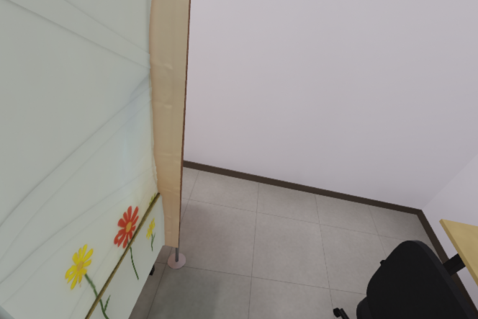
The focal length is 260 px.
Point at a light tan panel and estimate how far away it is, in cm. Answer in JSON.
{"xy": [165, 12], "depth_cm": 75.3}
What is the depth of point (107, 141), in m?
0.733
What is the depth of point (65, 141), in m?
0.565
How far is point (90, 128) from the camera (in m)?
0.642
